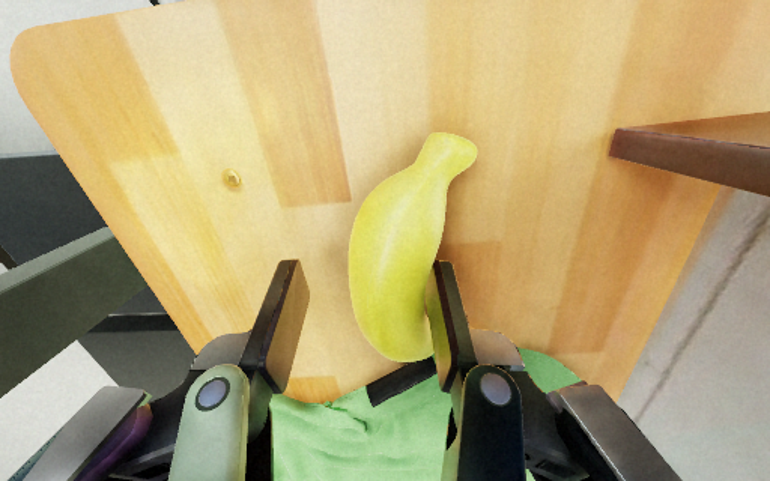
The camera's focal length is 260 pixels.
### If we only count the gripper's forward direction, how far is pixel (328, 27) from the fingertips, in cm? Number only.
3.1

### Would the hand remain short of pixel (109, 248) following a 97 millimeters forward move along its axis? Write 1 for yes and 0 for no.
1

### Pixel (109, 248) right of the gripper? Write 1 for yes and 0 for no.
0

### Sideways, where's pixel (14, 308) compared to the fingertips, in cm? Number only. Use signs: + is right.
-35.8

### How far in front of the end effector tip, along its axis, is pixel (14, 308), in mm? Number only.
83

